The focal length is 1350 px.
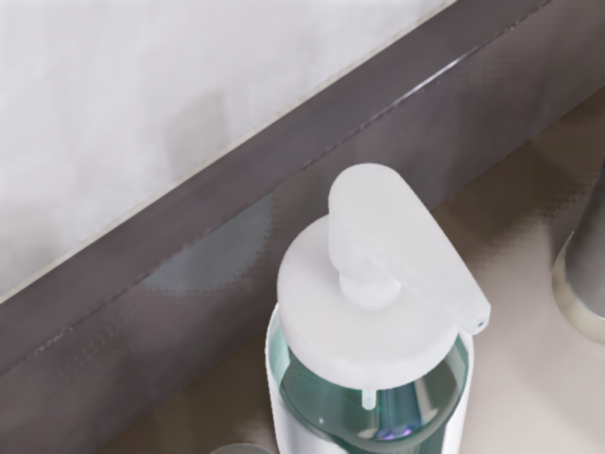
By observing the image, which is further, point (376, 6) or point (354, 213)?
point (376, 6)

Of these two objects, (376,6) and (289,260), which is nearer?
(289,260)

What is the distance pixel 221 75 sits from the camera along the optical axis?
427 mm

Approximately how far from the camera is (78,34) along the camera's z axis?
0.364 meters

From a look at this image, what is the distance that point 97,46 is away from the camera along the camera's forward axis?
37.4cm

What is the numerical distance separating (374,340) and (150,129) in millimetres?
96

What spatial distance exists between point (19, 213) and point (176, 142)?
59 mm

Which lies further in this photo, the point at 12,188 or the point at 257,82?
the point at 257,82

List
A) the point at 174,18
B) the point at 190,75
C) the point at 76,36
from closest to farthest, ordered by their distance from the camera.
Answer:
the point at 76,36, the point at 174,18, the point at 190,75

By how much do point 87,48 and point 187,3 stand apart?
34 millimetres

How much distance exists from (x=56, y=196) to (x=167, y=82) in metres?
0.049

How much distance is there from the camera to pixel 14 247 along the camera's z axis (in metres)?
0.420

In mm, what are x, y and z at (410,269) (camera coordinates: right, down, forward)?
(29, 11, 363)

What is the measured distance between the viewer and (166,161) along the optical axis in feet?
1.452

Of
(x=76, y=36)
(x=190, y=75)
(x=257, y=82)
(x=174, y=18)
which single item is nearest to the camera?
(x=76, y=36)

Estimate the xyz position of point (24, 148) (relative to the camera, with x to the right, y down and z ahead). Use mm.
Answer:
(-79, -22, 386)

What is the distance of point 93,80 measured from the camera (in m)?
0.384

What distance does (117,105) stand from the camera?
401mm

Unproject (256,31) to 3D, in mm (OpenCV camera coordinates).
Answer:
(-14, -61, 422)

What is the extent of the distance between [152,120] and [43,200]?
0.137 ft

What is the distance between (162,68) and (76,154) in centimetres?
3.7

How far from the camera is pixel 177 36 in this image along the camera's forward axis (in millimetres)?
395

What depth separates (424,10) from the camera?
48.6cm
